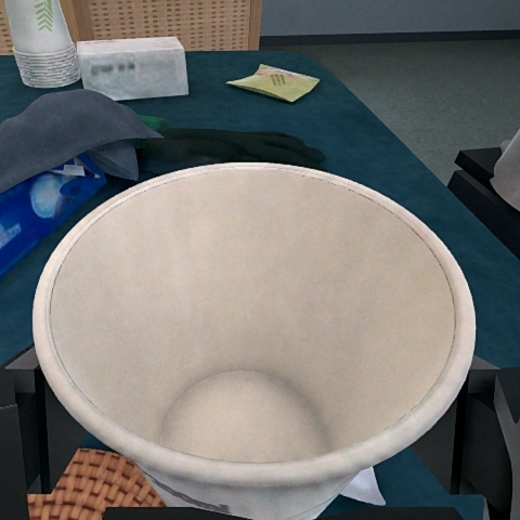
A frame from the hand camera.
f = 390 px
Operator: Give the vertical distance between the gripper's pointing direction and the grey cloth at (14, 155) in the hand-mounted camera view.
Robot: Up by 7.3 cm
Operator: Is the grey cloth at (14, 155) found on the right side of the jaws from the camera's view?
Robot: No
Operator: how much further forward from the gripper tips to the grey cloth at (14, 155)
Robot: ~16.2 cm
